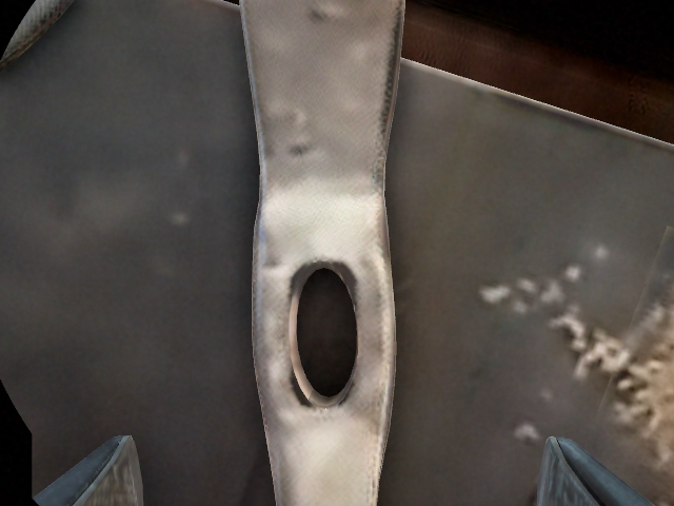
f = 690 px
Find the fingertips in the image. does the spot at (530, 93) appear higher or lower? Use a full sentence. The spot at (530, 93) is higher in the image.
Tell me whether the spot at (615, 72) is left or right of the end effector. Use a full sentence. Aligning the TCP with the spot at (615, 72) requires a shift to the right.
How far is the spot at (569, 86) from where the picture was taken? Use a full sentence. From where the picture was taken, the spot at (569, 86) is about 15.7 inches away.
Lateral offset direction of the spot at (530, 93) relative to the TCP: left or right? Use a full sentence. Aligning the TCP with the spot at (530, 93) requires a shift to the right.
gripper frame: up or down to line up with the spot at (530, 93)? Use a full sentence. For pointing at the spot at (530, 93), the required vertical shift in gripper coordinates is down.
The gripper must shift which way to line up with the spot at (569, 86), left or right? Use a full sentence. Relative to the gripper, the spot at (569, 86) is on the right.
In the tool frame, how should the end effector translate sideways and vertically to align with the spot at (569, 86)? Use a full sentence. The alignment correction needed for the spot at (569, 86) in the gripper's frame is 5.3 inches to the right and 0.7 inches down.
